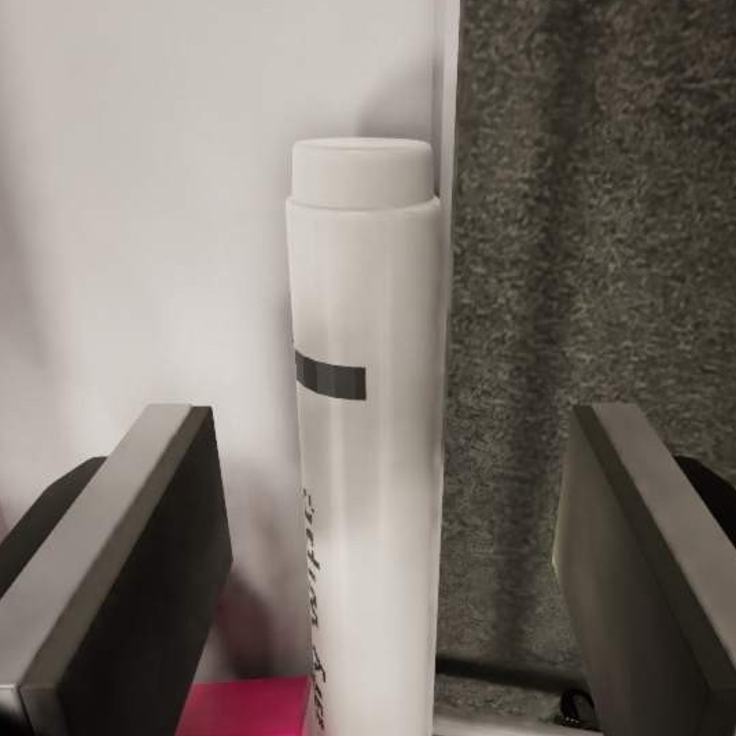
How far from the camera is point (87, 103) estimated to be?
7.4 centimetres

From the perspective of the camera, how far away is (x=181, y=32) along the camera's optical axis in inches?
2.70

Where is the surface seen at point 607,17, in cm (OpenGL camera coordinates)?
(23.1, 33.7, -61.1)

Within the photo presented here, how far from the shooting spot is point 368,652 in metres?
0.08

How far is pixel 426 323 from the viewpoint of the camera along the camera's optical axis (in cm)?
6.3

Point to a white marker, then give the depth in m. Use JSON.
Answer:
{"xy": [356, 304], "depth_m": 0.060}

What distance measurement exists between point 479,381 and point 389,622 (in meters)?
0.74

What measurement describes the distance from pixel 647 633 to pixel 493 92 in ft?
2.28

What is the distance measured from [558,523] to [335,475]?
28 mm

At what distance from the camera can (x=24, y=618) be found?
0.147ft

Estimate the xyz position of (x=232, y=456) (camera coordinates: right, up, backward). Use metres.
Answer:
(-0.018, -0.012, -0.090)

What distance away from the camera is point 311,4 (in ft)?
0.21

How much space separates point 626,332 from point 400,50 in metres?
0.72

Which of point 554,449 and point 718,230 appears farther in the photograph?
point 554,449

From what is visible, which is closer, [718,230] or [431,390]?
[431,390]

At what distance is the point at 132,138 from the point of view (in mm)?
75

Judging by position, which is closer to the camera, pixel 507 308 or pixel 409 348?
pixel 409 348

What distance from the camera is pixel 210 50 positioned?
6.8cm
